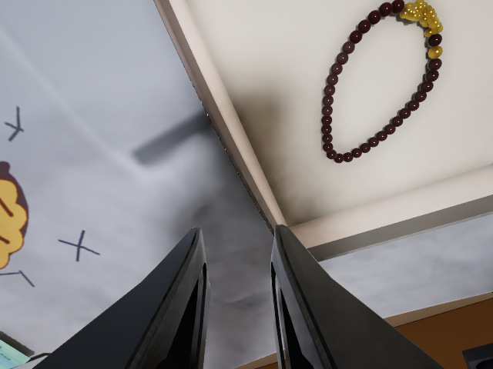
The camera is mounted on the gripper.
Question: whats the distance gripper tips -> the dark red bead bracelet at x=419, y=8
I need it in meters.
Answer: 0.12m

Question: Is the point at x=275, y=137 on the gripper's right or left side?
Answer: right

Question: Where does the point at x=64, y=328 sit laterally compared with the fingertips (meters)?
Answer: left 0.15m

Question: How much does the wrist need to advance for the fingertips to be even with the point at x=435, y=290 (meters)?
Answer: 0.08m

Question: How far left or right should I steer the arm to line up with the point at x=435, y=290 (meters)?
Answer: right 0.17m

Question: tcp to the point at x=275, y=137 along the approach axis, how far
I need it in meters.
Answer: 0.07m

Question: Tell me the distance from the viewpoint to the point at x=64, y=328. I need it in meters.
Answer: 0.25m

